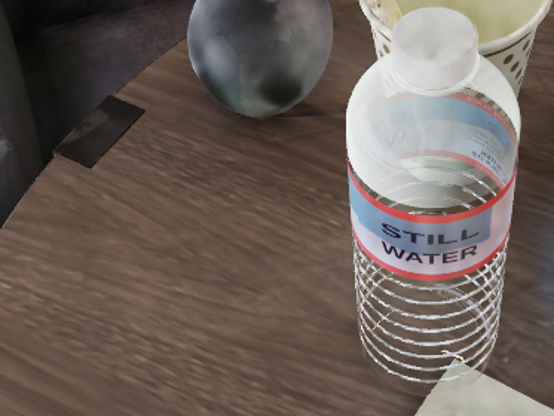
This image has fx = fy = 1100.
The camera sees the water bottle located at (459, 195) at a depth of 381 millimetres.
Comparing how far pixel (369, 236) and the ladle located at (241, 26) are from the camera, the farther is the ladle located at (241, 26).
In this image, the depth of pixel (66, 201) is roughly 594 millimetres.
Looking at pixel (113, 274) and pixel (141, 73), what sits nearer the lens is pixel (113, 274).
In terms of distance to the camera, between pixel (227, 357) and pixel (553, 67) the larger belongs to pixel (553, 67).
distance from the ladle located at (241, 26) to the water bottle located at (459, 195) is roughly 230 millimetres
